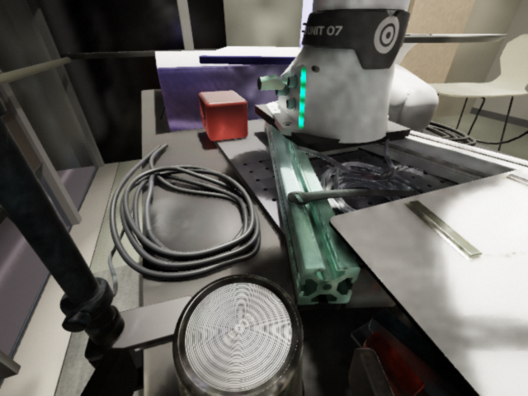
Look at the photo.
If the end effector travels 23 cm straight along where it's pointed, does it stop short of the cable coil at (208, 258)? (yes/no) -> No
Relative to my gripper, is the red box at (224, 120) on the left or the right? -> Left
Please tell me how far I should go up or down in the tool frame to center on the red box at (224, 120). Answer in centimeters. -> Up 3.9 cm
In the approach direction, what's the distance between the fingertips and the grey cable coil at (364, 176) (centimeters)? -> 18.0 cm
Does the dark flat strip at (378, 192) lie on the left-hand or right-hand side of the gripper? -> Right
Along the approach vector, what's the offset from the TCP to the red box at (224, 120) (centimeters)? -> 37.3 cm
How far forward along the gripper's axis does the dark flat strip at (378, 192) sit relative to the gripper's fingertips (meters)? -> 0.151 m
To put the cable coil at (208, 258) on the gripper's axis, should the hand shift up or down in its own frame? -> Down
